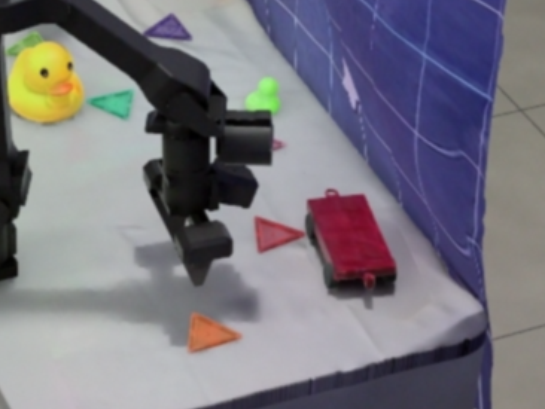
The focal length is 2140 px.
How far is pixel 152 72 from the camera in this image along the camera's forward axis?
7.978ft

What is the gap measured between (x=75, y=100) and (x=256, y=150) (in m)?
0.495

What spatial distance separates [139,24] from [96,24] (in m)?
0.717

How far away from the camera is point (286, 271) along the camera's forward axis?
2674 mm

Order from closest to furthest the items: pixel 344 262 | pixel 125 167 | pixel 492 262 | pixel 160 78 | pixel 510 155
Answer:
pixel 160 78 → pixel 344 262 → pixel 125 167 → pixel 492 262 → pixel 510 155

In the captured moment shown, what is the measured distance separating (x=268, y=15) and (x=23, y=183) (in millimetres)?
673

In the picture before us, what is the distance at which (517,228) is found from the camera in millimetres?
4001

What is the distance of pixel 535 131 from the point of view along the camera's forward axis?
13.973 ft

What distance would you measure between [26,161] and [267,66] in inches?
23.35

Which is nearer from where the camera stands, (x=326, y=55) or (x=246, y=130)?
(x=246, y=130)

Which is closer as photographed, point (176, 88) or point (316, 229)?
point (176, 88)

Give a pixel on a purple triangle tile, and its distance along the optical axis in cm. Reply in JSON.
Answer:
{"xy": [171, 26], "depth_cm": 310.4}

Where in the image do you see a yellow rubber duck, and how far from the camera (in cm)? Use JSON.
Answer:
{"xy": [46, 95], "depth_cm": 288.4}

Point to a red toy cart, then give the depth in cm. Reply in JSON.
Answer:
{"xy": [365, 246], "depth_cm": 265.7}

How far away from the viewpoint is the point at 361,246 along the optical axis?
8.716ft

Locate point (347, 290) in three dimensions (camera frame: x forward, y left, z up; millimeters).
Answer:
(2650, -93, -107)

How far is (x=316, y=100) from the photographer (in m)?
2.982

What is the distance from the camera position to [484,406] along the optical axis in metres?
2.757

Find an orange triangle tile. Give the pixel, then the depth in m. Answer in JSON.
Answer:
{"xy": [201, 335], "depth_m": 2.558}

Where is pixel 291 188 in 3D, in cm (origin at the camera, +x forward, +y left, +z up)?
(281.4, -2.4, 2.2)

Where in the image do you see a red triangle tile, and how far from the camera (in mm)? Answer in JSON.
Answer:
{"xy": [264, 228], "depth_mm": 2732}

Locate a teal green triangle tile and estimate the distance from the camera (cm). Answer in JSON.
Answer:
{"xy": [116, 103], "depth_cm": 293.8}

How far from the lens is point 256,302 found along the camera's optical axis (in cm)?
262.1
